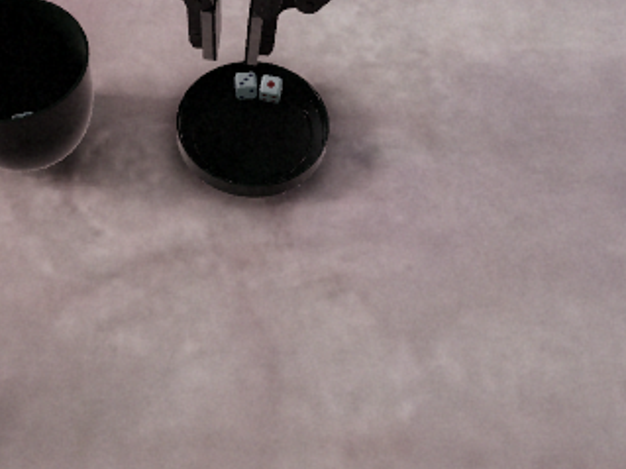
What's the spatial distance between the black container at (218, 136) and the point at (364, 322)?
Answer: Best guess: 0.129 metres.
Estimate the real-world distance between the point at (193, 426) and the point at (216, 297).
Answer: It comes to 0.064 metres.
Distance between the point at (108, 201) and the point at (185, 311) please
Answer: I'd say 0.074 metres.
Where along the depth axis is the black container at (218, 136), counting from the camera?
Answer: The camera is 0.453 metres from the black container at (218, 136).
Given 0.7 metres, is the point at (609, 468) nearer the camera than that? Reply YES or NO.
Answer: YES
